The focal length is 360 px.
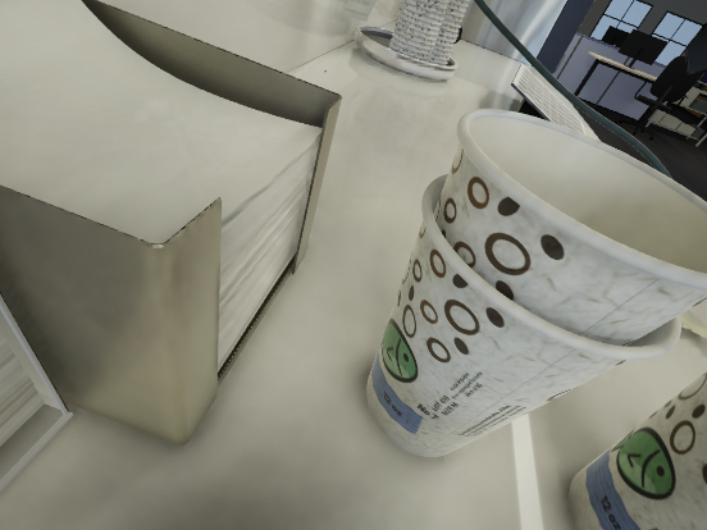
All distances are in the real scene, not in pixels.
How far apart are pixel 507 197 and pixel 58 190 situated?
5.42 inches

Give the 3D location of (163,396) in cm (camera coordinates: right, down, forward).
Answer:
(-6.4, 4.4, 12.3)

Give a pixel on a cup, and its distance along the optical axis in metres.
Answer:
(477, 365), 0.111 metres

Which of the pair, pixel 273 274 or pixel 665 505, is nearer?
pixel 665 505

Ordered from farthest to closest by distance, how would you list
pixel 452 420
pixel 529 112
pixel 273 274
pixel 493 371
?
pixel 529 112 → pixel 273 274 → pixel 452 420 → pixel 493 371

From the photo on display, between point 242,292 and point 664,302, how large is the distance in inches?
5.73

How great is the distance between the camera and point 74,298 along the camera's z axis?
99 millimetres

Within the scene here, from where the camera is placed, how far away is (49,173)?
125mm

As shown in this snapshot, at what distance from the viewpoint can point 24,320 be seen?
4.50 inches

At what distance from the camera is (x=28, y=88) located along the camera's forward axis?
5.69 inches

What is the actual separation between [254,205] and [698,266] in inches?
5.76

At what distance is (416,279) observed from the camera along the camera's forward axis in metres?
0.12

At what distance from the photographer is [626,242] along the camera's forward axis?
0.13m

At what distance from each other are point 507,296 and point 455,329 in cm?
2.2

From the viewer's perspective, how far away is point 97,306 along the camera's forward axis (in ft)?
0.32

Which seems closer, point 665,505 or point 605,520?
point 665,505

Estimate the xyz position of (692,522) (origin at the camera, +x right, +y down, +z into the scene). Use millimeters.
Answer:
(114, 87, 117)

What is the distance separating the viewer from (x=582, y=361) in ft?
0.31
